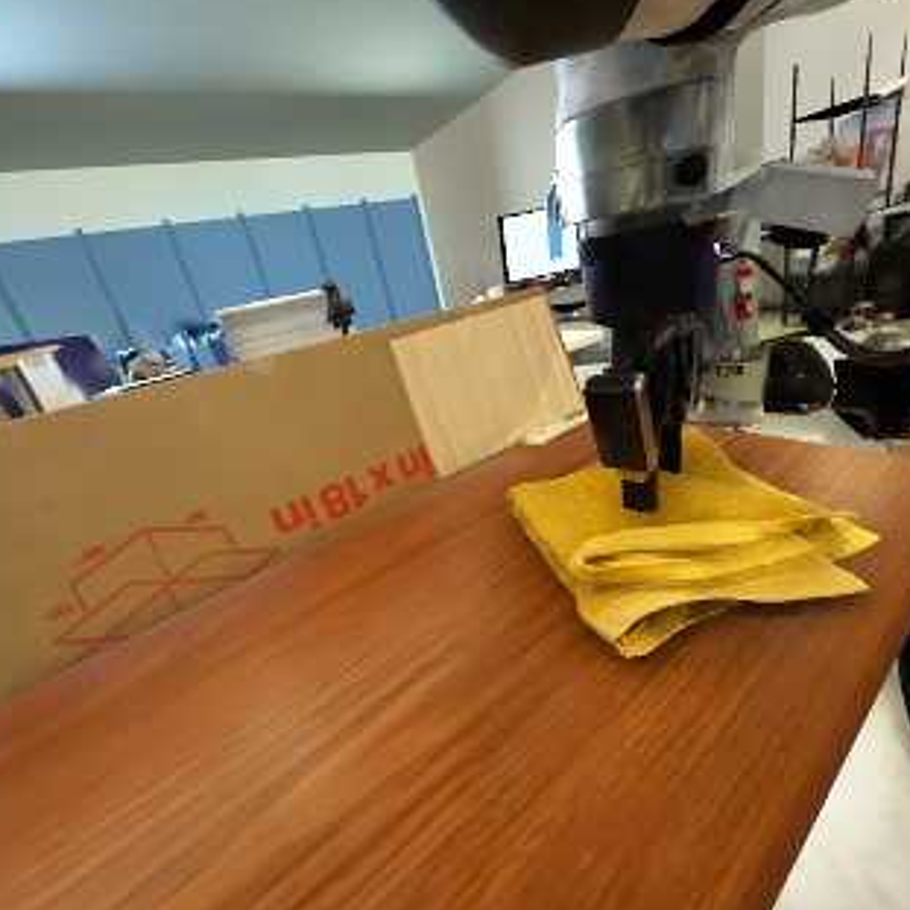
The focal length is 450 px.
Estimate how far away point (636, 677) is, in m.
0.21
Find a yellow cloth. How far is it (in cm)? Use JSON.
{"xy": [633, 583], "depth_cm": 24.9}
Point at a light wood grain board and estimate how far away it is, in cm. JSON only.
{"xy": [469, 364], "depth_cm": 49.5}
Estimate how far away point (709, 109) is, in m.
0.20
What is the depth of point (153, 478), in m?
0.34
